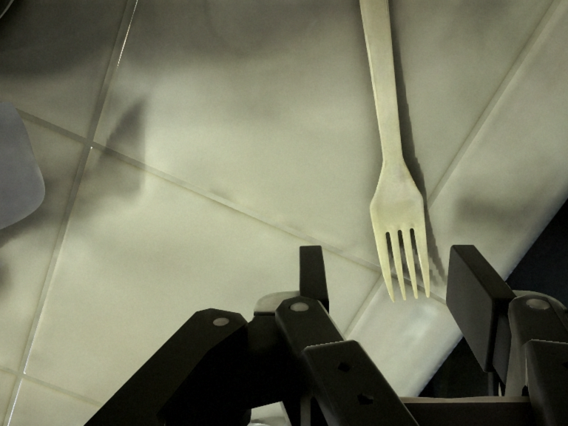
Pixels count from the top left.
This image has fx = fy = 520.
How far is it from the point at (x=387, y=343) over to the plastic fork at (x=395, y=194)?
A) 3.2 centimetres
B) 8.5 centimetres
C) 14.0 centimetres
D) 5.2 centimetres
B)
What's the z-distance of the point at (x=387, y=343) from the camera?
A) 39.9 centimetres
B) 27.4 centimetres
B)
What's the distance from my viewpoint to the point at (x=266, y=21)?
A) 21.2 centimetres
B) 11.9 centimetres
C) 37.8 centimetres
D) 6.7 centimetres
A)
